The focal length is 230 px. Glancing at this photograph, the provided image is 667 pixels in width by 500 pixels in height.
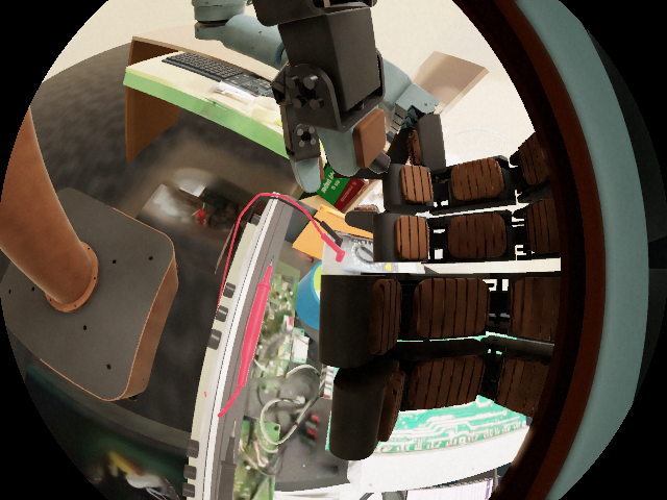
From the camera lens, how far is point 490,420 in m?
0.189

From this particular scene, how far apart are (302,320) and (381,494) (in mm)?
277

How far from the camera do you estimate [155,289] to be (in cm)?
44.4

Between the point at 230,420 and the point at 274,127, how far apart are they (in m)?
0.503

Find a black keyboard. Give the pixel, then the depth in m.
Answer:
(233, 80), 0.457 m

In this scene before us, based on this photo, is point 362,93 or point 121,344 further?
point 121,344

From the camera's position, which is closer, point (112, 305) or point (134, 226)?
point (112, 305)

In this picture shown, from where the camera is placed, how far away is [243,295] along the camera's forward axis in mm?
183

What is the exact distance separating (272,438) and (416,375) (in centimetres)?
20.3

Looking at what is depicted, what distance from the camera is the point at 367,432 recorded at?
0.124 feet

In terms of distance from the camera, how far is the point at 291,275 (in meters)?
0.287

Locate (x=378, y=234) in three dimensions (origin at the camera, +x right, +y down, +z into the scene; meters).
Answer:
(0.018, -0.006, 0.091)

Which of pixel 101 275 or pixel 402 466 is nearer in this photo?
pixel 402 466

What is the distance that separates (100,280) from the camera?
35.9 centimetres

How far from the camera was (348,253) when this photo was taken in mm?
287

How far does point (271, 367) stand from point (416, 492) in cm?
27.7

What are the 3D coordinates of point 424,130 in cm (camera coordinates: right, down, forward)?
(6.1, -8.0, 13.3)

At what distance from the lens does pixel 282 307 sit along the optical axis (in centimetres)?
25.9

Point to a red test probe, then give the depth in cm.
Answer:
(249,334), 15.6 cm
